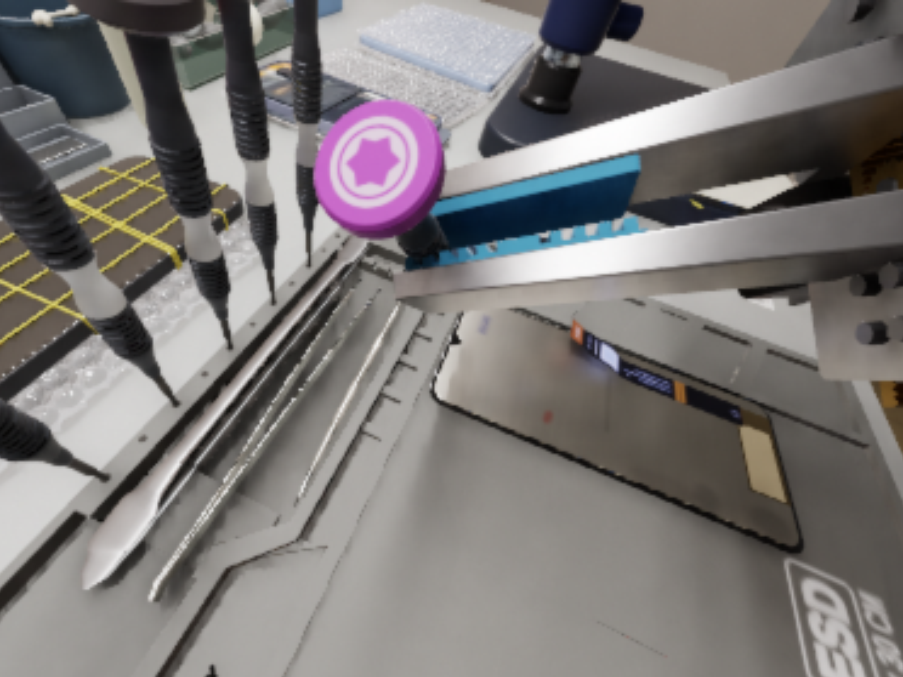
How wide is the purple-capped screwdriver at <355, 180>, so I know how far to open the claw? I need it in centimetres. Leave out the unit. 1.9
Find which of the purple-capped screwdriver at <355, 180> and the phone screen at <661, 413> lies farther from the camera. phone screen
